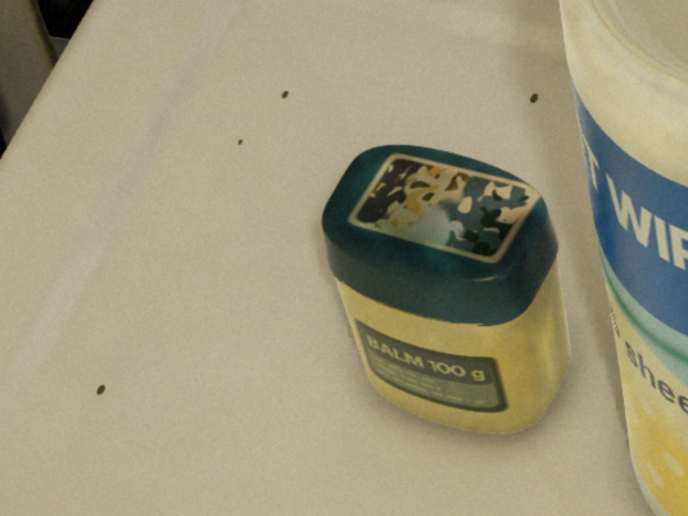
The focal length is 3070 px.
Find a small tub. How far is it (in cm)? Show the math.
Location: (402, 351)
Endpoints: (363, 360), (569, 341)
Apparent size = √((569 - 363)² + (360 - 341)²) = 207 px
Actual size ≈ 5.9 cm
Distance from the camera = focal length · actual size / apparent size = 3070 · 5.9 / 207 = 87.5 cm
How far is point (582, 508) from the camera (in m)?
0.87
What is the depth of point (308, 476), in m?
0.89
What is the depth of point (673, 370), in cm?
77.6
